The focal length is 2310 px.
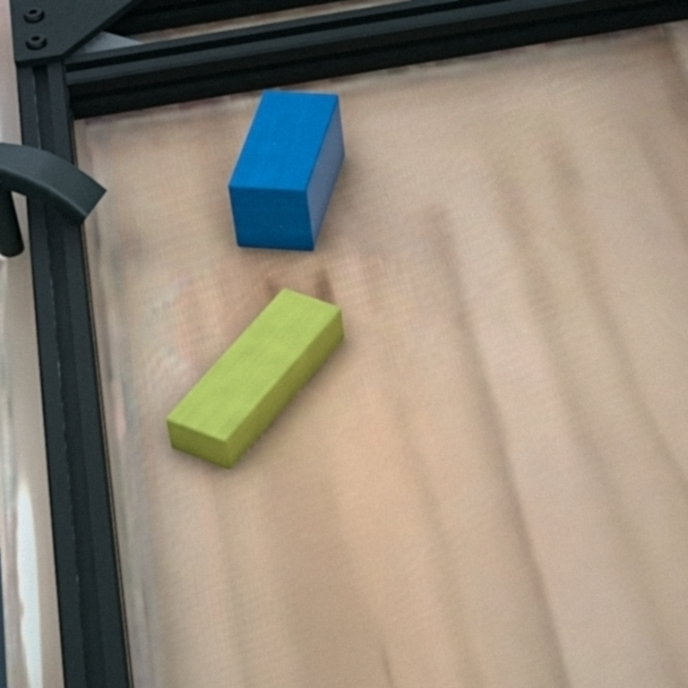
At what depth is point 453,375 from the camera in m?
0.814

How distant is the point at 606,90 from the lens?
0.931 metres

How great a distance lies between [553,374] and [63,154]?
219 millimetres

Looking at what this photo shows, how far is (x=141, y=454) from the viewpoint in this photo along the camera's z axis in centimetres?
79.9

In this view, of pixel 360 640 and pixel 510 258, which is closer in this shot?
pixel 360 640

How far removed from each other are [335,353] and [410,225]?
75 millimetres

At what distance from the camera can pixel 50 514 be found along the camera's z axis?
0.754 metres

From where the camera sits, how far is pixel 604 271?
849mm

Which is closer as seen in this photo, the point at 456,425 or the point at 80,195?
the point at 456,425

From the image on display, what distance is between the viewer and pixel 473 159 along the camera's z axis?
0.906m

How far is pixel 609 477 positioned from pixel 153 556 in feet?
0.504

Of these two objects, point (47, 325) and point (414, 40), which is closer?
point (47, 325)

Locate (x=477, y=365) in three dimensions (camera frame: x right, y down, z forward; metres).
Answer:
(0.047, 0.007, 0.817)

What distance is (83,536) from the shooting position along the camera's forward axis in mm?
751

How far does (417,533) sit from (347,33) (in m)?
0.263

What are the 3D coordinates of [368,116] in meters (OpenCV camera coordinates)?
(0.010, -0.092, 0.933)

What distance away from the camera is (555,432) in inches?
31.06
